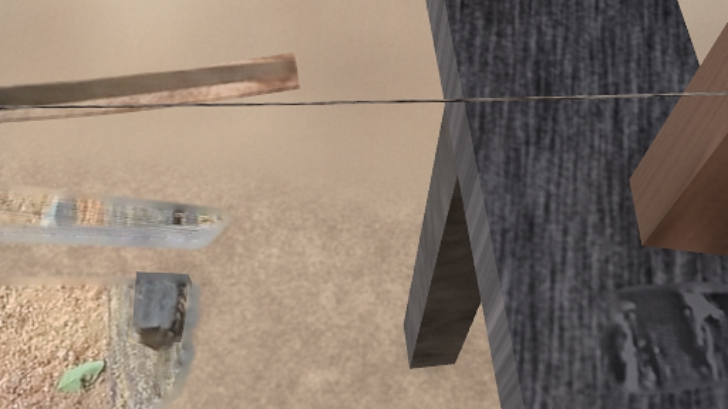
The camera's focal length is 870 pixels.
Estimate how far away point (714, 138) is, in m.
0.388
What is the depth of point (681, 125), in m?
0.423
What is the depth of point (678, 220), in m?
0.452
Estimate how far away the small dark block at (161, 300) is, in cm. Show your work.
True span ≈ 10.8 cm
Opposite edges: (159, 343), (164, 272)
Span in pixels = √((164 - 159)² + (343 - 272)²) = 71 px
Depth = focal length · true span / span in pixels = 870 · 10.8 / 71 = 132.3 cm
